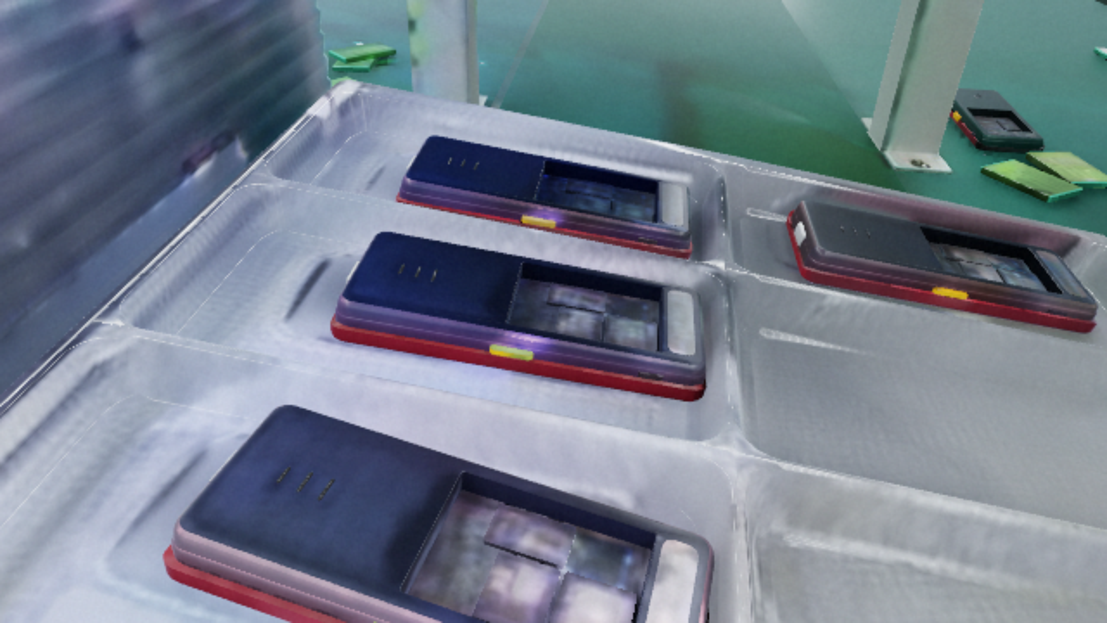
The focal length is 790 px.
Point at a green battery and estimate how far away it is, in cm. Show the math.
Pixel: (1031, 175)
Opposite edges: (990, 164), (1069, 197)
Size in the image = √((1069 - 990)² + (197 - 164)²) = 86 px
Real size ≈ 5.7 cm
Distance = focal length · real size / size in the image = 790 · 5.7 / 86 = 52.4 cm
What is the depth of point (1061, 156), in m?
0.59
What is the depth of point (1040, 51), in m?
0.86
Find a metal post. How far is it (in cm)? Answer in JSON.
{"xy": [914, 47], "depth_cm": 55.7}
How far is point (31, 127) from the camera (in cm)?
26.7
